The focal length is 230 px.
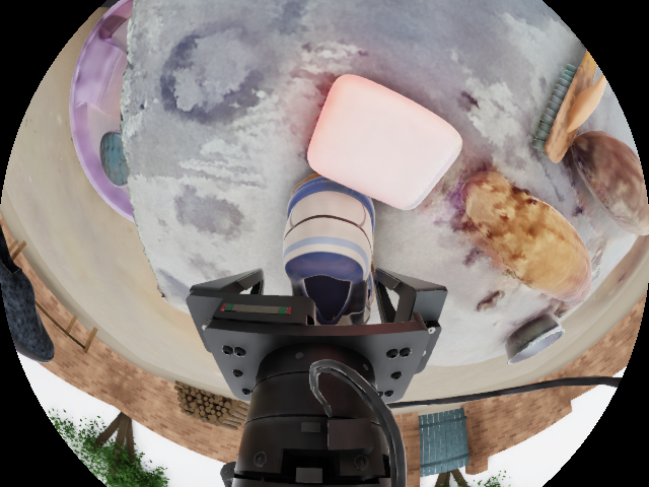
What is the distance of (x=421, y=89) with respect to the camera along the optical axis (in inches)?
4.22

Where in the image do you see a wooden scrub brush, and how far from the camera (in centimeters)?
(549, 140), 9.1 centimeters

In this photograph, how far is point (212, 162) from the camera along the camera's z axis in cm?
14.8

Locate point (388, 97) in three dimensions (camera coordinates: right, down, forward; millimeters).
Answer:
(33, -74, 95)

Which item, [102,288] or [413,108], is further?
[102,288]

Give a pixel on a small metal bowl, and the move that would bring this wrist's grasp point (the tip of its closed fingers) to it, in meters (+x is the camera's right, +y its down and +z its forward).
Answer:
(521,345), offset (0.365, 0.158, 0.080)

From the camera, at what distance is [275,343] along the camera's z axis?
0.087 meters

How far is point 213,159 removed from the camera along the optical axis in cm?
14.6

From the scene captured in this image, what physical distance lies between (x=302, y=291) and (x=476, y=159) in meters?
0.154

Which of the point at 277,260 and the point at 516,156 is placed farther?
the point at 277,260

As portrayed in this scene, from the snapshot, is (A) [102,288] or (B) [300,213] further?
(A) [102,288]

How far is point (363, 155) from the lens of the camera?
0.114 metres

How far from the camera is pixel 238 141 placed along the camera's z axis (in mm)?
138

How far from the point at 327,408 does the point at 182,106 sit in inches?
7.49

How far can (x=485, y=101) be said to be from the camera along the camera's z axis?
10.2cm

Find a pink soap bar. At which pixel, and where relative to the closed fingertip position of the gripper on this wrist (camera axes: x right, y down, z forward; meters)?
(402,135), offset (0.045, -0.085, -0.085)

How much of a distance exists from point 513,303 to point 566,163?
0.726 ft

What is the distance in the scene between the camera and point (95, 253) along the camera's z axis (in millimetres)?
740

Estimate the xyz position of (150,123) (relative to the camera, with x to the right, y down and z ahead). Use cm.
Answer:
(-13.8, -9.6, 12.3)

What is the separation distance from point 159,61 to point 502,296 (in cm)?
43.8
